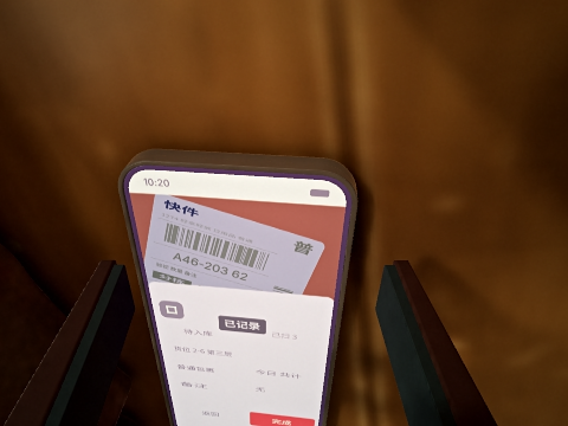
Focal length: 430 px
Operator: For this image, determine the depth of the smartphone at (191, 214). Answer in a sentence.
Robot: Relative to the camera, the smartphone at (191, 214) sits at a depth of 14.3 centimetres.
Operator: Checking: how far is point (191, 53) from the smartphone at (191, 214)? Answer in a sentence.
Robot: As the crow flies, point (191, 53) to the smartphone at (191, 214) is 5.1 centimetres.
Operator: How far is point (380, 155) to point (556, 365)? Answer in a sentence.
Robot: Point (556, 365) lies at a distance from point (380, 155) of about 12.4 centimetres.
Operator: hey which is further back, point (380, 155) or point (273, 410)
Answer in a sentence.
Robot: From the camera's viewpoint, the farther of point (380, 155) and point (273, 410) is point (273, 410).
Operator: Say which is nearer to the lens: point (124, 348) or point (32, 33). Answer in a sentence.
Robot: Looking at point (124, 348) and point (32, 33), the camera sits closer to point (32, 33).
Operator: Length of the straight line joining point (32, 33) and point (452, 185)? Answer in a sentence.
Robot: Measured in 3D, the distance from point (32, 33) to point (452, 185) is 13.7 centimetres.
